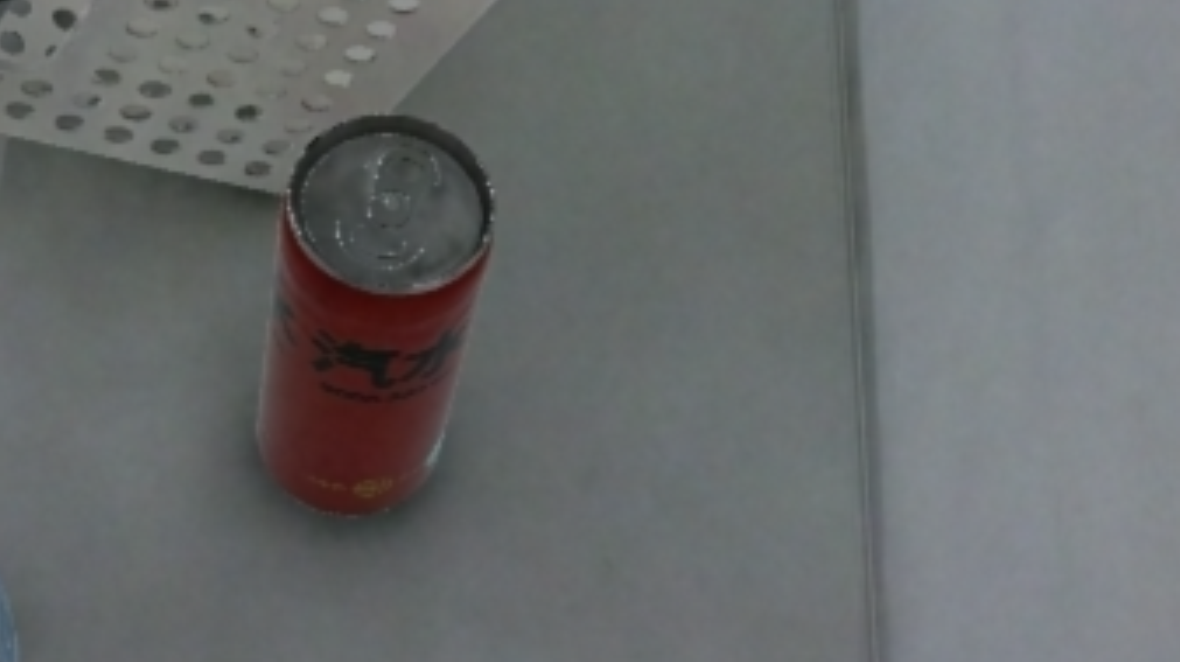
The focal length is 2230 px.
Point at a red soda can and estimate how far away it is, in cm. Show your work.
Location: (348, 411)
Opposite edges: (273, 290), (468, 339)
Size in the image = sqrt((468 - 273)^2 + (339 - 290)^2) = 201 px
Physical size: about 5.5 cm
Distance = focal length * physical size / size in the image = 2230 * 5.5 / 201 = 61.0 cm
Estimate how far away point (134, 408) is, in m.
0.701
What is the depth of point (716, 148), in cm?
79.2
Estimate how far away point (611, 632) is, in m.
0.689
